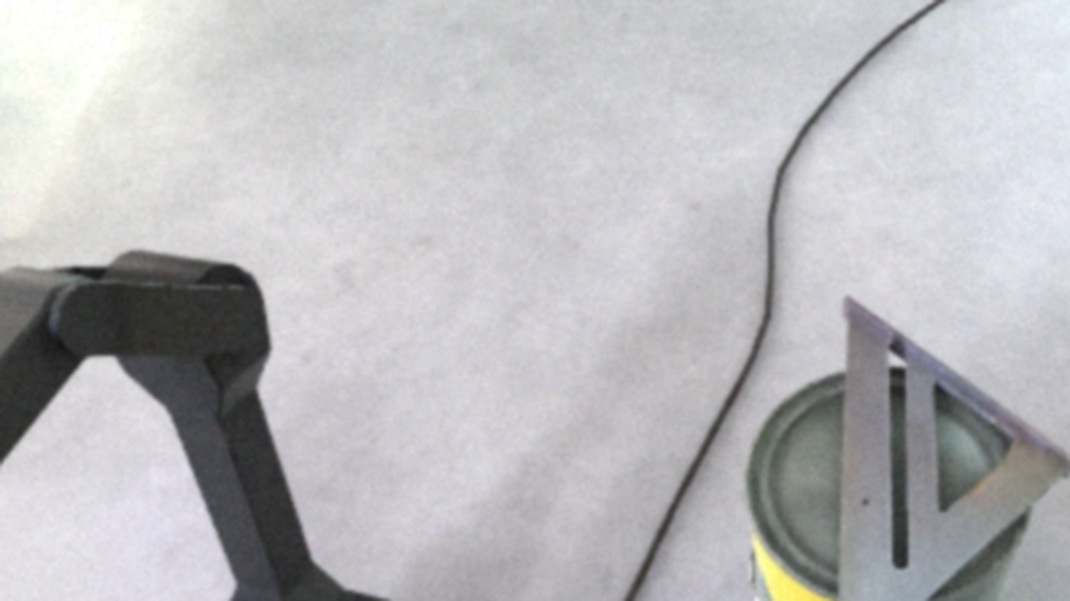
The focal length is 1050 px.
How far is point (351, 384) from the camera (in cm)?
102.2
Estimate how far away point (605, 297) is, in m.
1.039
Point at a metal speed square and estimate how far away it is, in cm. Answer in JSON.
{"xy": [861, 580], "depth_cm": 57.3}
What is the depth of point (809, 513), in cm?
61.1
